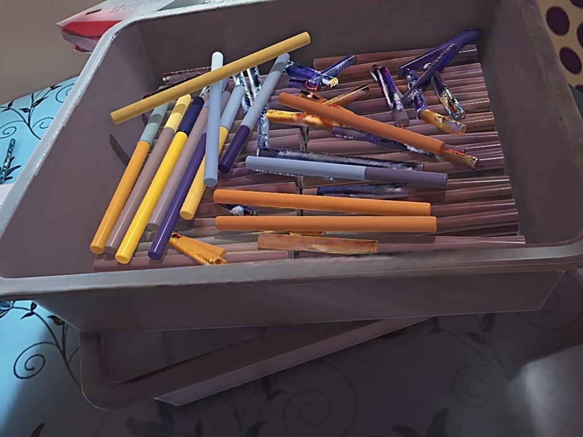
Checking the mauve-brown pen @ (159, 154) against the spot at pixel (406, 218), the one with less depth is the spot at pixel (406, 218).
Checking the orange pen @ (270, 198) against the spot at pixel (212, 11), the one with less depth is the orange pen @ (270, 198).
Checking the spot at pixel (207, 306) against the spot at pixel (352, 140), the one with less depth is the spot at pixel (207, 306).
